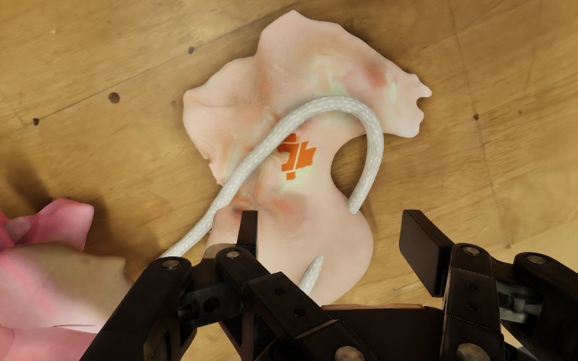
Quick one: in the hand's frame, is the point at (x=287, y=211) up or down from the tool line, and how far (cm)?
down: 5.2

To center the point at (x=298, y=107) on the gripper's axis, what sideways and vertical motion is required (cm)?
left: 0.5, up: 3.8

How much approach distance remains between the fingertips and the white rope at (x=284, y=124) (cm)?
11.9

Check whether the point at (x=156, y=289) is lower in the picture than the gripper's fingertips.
yes

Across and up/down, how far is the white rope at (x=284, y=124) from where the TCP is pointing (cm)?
left: 1.5, up: 2.6

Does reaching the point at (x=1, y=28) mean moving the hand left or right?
left

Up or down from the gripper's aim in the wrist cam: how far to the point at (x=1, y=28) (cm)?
up: 9.5

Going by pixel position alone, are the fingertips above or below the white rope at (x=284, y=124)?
below

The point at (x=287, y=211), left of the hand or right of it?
left

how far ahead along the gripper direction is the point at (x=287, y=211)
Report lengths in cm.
12.9

